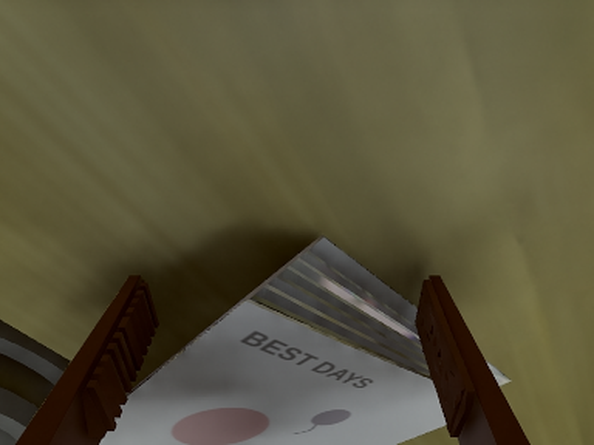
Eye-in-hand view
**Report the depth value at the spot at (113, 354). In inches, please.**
4.4

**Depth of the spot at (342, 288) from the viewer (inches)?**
5.2

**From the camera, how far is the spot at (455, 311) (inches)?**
4.7

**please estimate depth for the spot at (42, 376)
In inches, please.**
8.4

